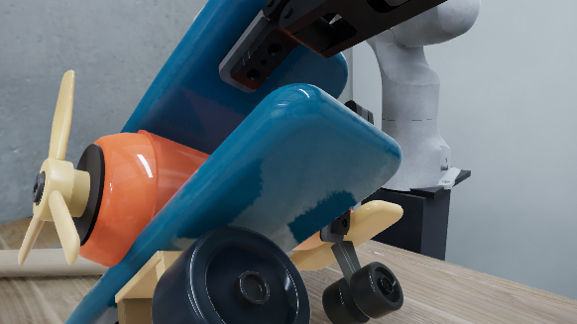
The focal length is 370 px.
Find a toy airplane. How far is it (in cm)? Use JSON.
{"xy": [232, 158], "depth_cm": 13.3}
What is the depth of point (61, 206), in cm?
15.2
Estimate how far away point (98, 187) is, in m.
0.173
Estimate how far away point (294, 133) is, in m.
0.125
